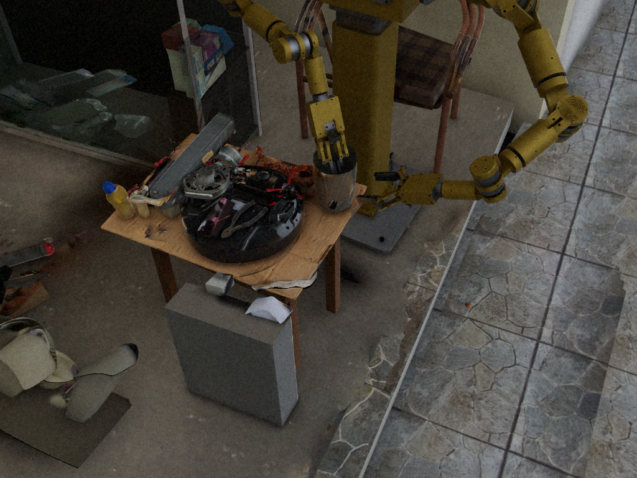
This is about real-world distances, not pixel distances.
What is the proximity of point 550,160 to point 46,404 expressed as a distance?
211.7 centimetres

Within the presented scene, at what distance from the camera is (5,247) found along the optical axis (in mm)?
2556

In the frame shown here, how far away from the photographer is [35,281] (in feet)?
7.044

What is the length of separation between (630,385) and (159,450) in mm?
1437

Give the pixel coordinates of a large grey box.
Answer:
(265,377)

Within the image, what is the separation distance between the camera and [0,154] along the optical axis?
291.8 cm

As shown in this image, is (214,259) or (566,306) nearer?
(214,259)

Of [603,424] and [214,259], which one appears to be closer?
[214,259]

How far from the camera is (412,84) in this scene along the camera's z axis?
2516mm

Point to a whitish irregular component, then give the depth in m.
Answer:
(142, 201), 1.944 m

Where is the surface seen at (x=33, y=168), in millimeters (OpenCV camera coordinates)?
(-1142, -281, 2849)

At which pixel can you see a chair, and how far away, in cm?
[445,98], 249.1 cm

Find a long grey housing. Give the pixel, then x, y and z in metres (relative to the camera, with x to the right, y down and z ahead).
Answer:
(192, 156), at (-0.356, -0.233, 2.006)

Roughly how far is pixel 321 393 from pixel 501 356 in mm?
607

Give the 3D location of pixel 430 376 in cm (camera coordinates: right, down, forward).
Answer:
(35.5, 43.3, 224.3)

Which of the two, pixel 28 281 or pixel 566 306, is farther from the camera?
pixel 566 306

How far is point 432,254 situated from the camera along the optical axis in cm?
248.4

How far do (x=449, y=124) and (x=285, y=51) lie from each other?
138.4 cm

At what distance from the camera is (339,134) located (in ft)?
6.118

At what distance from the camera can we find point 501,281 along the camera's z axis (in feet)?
8.202

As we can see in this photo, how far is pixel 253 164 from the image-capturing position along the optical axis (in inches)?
85.28
